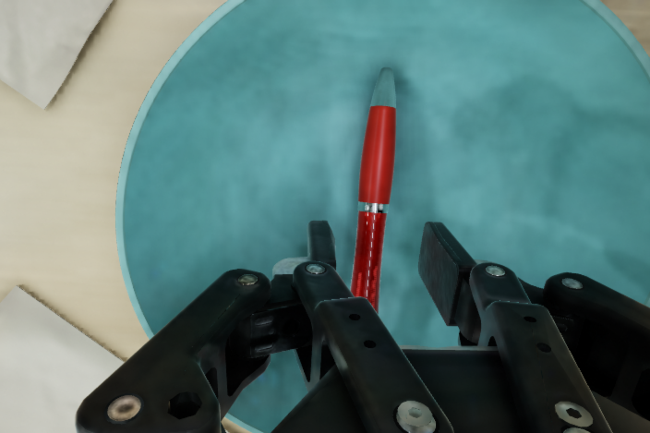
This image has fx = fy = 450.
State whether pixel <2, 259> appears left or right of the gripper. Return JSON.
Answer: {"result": "left"}
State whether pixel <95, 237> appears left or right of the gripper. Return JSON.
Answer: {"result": "left"}
